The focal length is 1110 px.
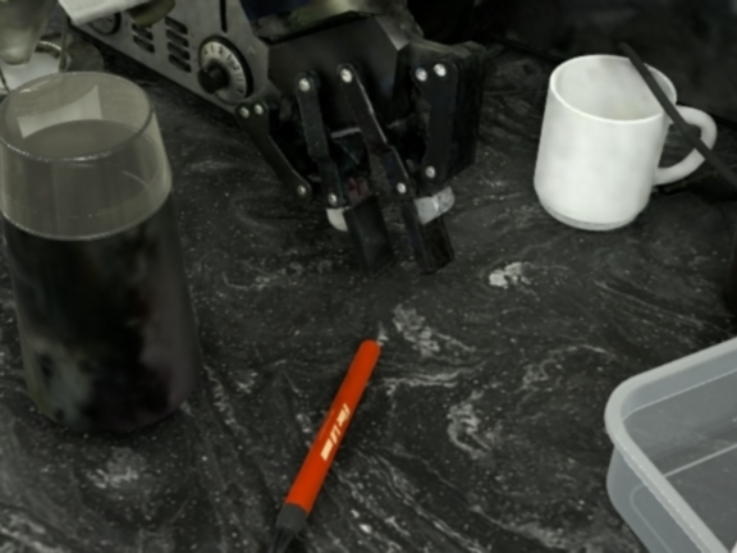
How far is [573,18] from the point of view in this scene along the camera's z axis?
87.1cm

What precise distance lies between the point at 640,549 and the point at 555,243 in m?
0.23

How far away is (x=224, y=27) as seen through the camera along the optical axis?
751 mm

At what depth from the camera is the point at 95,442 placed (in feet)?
1.93

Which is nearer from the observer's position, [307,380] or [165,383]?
[165,383]

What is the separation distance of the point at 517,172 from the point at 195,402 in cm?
29.9

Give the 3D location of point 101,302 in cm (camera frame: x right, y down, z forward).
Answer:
(-12.9, 1.3, 53.4)

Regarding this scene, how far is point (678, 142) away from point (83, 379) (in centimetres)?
47.3

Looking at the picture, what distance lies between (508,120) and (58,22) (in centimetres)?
38.3

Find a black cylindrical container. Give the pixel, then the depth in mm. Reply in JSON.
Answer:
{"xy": [81, 306], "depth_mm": 534}

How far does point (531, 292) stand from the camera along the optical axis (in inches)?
27.20

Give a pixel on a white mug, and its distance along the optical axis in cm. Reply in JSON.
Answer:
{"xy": [614, 183], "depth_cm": 70.3}

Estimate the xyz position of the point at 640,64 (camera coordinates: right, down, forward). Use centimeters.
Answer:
(17.2, -13.4, 71.1)

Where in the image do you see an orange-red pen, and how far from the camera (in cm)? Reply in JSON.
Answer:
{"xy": [302, 492], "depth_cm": 55.4}

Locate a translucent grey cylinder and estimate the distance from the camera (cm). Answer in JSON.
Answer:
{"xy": [68, 165], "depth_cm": 48.6}

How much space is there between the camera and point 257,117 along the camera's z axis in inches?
21.38

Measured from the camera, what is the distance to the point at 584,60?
0.73m

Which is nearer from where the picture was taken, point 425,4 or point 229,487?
point 229,487

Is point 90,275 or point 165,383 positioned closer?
point 90,275

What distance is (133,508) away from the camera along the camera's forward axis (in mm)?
559

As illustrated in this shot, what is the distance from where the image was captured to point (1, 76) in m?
0.65
